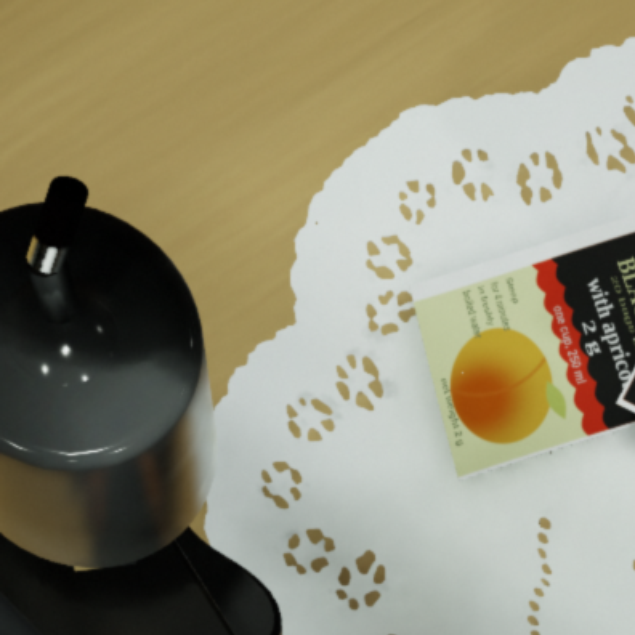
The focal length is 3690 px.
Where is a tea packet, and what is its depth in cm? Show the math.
Position in the image: (499, 382)
Opposite edges: (519, 250), (580, 442)
Apparent size = √((580 - 519)² + (442 - 250)²) = 201 px
Real size ≈ 5.2 cm
Distance = focal length × real size / apparent size = 3690 × 5.2 / 201 = 95.5 cm
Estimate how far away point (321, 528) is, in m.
0.89
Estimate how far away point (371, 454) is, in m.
0.90
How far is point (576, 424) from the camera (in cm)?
90.3
